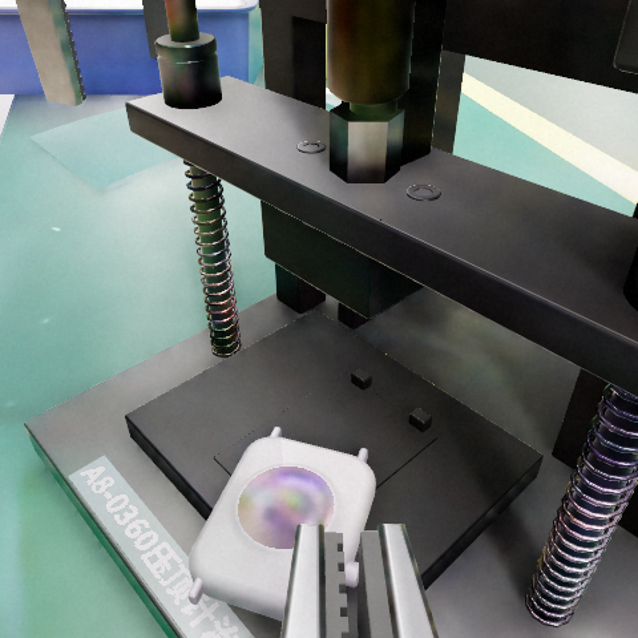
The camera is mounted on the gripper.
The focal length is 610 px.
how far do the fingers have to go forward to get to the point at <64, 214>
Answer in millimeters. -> That'd be 282 mm.
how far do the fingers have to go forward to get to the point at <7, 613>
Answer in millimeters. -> That'd be 50 mm.
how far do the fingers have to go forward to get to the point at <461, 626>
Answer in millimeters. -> That'd be 32 mm.
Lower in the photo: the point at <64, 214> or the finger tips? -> In the photo, the finger tips appear lower than the point at <64, 214>.
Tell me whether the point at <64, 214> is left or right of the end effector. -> The answer is left.
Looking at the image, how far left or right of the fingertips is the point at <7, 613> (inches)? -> I'd say 3.7 in left.
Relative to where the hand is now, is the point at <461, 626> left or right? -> Right, I think.
